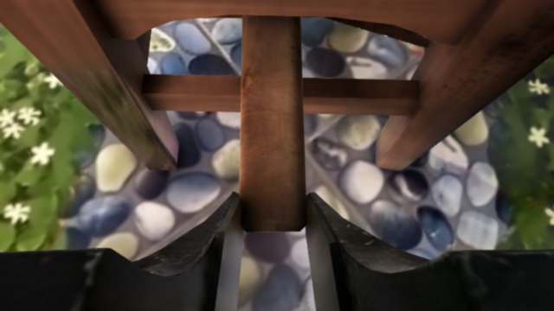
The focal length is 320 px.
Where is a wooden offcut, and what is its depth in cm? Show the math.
Pixel: (284, 156)
Endpoints: (240, 124), (303, 122)
Apparent size = sqrt((303 - 240)^2 + (124 - 122)^2) = 63 px
Actual size: about 2.9 cm
Distance = focal length * actual size / apparent size = 320 * 2.9 / 63 = 14.7 cm
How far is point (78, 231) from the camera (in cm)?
30.4
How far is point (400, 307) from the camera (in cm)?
4.8
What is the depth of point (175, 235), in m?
0.307
